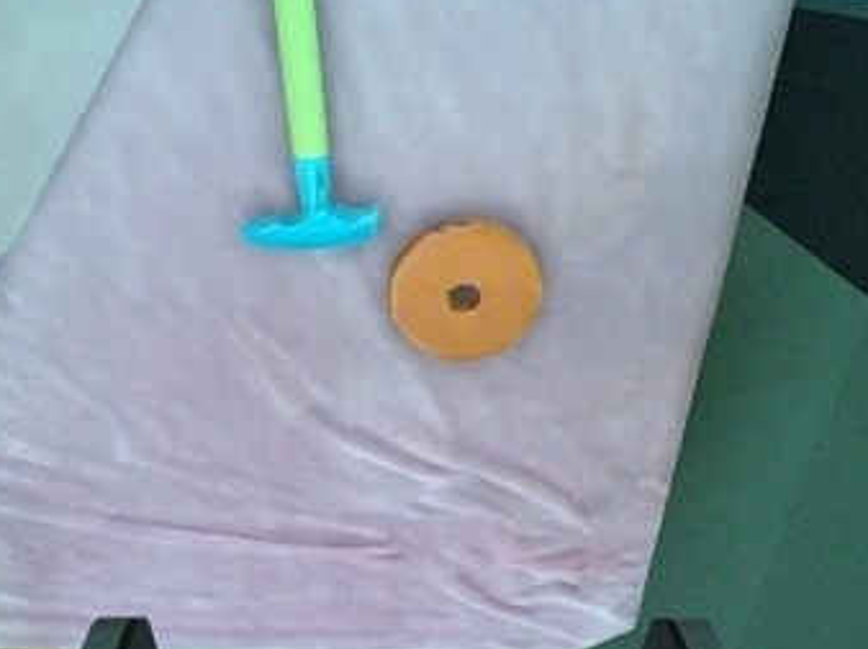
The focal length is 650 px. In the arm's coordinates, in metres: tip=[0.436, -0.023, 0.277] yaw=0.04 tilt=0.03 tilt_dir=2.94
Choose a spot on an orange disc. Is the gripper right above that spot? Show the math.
Orange disc: at (432, 262)
Going straight down, the gripper lands at: (401, 154)
Gap right in the picture ≈ 0.018 m
Gap up in the picture ≈ -0.057 m
Picture right, in the arm's axes = (cos(yaw), sin(yaw)) = (cos(0.04), sin(0.04)) = (0.999, 0.040)
Picture up, in the arm's axes = (-sin(yaw), cos(yaw)) = (-0.040, 0.999)
Move = gap right × picture right + gap up × picture up = 0.018 × (0.999, 0.040) + (-0.057) × (-0.040, 0.999) = (0.020, -0.056) m
Target = tip + move = (0.436, -0.023) + (0.020, -0.056) = (0.456, -0.079) m
Length of the move = √(0.020² + (-0.056)²) = 0.059 m
Lined up (within 0.02 m)? 0.059 ≥ 0.02, so no
